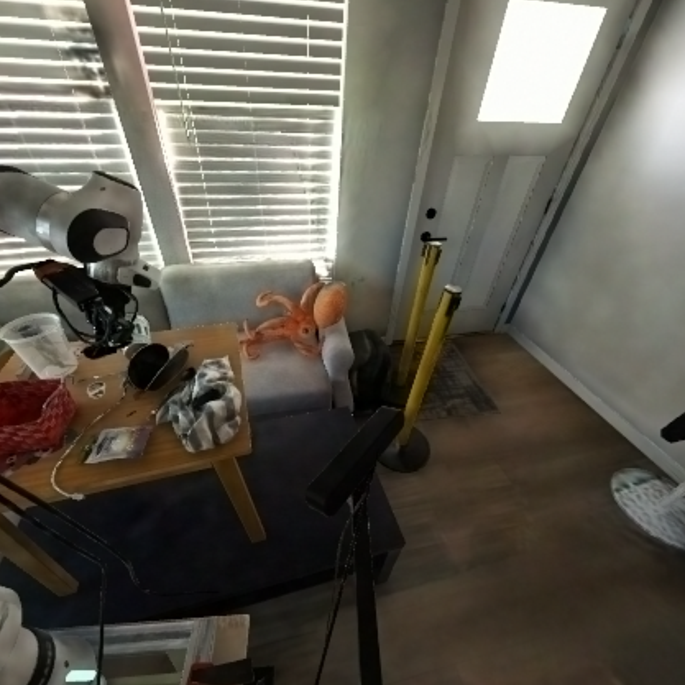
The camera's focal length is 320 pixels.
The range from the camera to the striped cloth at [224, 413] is 65.1 cm.
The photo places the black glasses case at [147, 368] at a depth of 80.2 cm.
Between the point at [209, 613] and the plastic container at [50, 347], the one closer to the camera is the plastic container at [50, 347].
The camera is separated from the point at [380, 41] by 147.8 cm.
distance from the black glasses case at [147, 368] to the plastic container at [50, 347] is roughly 20.9 cm
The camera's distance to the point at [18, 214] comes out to 43.1 cm.
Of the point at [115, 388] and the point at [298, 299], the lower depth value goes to the point at [115, 388].
